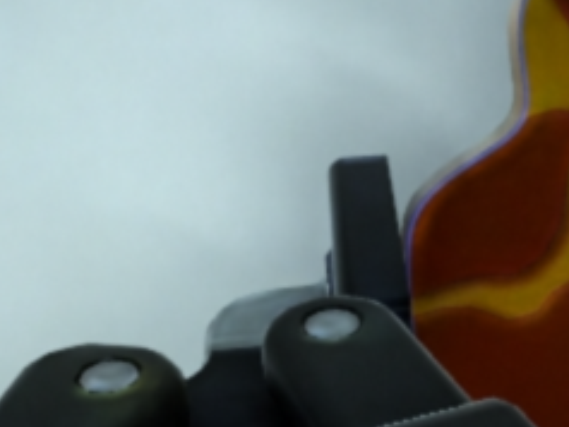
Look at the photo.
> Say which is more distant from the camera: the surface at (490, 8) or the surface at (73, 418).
surface at (490, 8)
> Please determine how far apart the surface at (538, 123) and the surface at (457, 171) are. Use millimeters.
10
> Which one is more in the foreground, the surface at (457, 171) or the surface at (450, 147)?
surface at (457, 171)
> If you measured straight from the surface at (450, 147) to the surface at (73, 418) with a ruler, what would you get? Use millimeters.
101
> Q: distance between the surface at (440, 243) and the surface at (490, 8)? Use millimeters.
53
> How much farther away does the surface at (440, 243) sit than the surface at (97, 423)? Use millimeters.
47
